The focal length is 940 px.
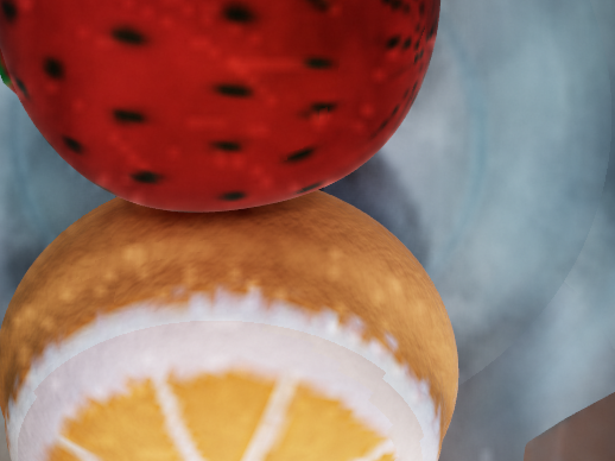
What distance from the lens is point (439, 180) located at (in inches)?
4.98

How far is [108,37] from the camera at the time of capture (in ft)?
0.254

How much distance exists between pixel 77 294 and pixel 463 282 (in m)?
0.059

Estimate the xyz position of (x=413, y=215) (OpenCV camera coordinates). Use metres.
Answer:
(0.015, -0.002, 0.129)

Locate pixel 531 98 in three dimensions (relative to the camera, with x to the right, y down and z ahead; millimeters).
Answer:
(29, -17, 122)

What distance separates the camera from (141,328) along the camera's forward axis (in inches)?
3.75

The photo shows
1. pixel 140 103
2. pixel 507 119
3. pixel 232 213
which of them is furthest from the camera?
pixel 507 119

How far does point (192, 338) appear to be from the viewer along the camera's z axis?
95mm

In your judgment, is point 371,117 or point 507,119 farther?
point 507,119

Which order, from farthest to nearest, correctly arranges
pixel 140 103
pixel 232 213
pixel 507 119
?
pixel 507 119
pixel 232 213
pixel 140 103

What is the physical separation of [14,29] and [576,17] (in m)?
0.068

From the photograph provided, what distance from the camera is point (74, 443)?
101 mm

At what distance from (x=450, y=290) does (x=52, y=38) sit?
2.97 inches

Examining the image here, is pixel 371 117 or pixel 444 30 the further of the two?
pixel 444 30

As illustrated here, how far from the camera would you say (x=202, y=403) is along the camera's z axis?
0.096 metres

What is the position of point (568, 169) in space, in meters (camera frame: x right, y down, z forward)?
(0.035, -0.008, 0.127)

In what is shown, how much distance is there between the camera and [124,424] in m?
0.098

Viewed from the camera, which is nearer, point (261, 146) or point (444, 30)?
point (261, 146)

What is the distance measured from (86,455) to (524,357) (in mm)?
66

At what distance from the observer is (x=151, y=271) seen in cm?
9.8

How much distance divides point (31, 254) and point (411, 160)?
5.5cm

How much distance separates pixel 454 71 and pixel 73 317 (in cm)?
5.6

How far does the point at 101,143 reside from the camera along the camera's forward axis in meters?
0.084
